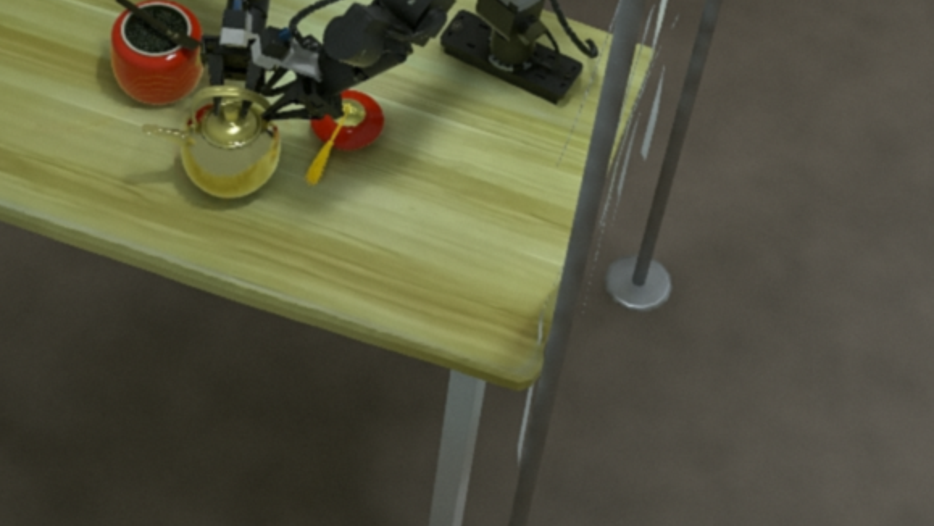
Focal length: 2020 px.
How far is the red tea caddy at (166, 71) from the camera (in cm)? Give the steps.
Real size ~ 13.4 cm
Endpoints: (111, 44), (196, 87)
Apparent size = sqrt((196 - 111)**2 + (87 - 44)**2) = 95 px
Depth = focal length * real size / apparent size = 2020 * 13.4 / 95 = 284.9 cm
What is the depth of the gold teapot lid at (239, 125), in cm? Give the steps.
Real size ~ 8.0 cm
Endpoints: (200, 125), (261, 125)
Apparent size = 261 - 200 = 61 px
Depth = focal length * real size / apparent size = 2020 * 8.0 / 61 = 264.9 cm
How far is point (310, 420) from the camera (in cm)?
335.1
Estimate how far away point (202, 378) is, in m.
3.386
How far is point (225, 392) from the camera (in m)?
3.372
